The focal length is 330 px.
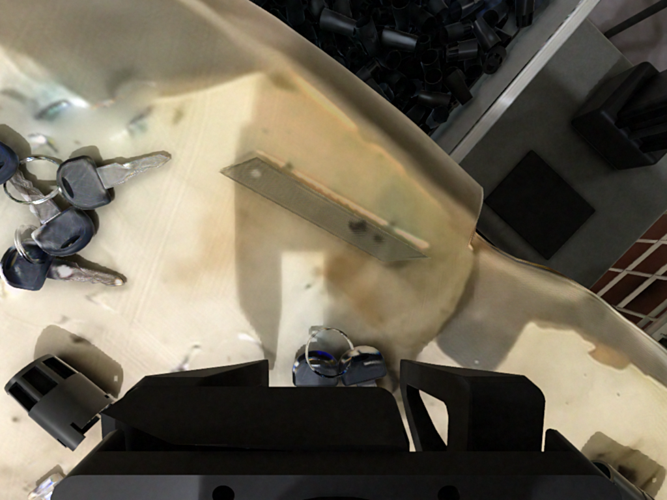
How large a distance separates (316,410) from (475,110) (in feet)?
1.325

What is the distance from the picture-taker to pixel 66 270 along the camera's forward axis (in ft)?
0.508

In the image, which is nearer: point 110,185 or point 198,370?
point 198,370

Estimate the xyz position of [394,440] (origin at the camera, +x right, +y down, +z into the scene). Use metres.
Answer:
(0.012, 0.038, 0.065)

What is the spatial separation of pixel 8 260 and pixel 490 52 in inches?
22.21

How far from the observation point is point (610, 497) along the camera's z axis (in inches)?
2.30

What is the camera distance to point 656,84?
1.898 ft

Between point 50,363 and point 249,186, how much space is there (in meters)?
0.129

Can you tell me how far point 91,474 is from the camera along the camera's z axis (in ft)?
0.190

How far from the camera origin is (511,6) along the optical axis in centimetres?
49.7

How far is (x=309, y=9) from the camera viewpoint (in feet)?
1.525

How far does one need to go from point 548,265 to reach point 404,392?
2.433 ft

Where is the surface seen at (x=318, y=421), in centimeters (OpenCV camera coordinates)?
(-0.3, 3.8, 7.3)

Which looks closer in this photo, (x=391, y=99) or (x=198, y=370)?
(x=198, y=370)

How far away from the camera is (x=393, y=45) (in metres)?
0.454

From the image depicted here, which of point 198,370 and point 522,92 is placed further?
point 522,92

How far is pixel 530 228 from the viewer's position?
72.4 centimetres
